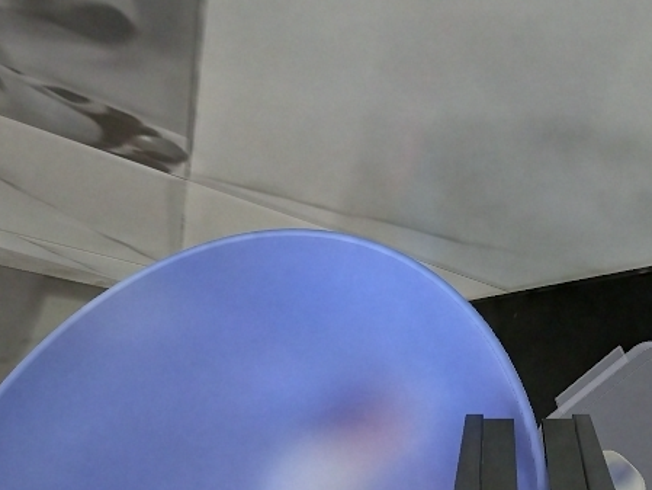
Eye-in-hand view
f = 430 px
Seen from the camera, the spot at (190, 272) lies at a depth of sixteen centimetres.
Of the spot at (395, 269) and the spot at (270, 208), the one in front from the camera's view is the spot at (395, 269).
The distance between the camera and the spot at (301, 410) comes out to eighteen centimetres.
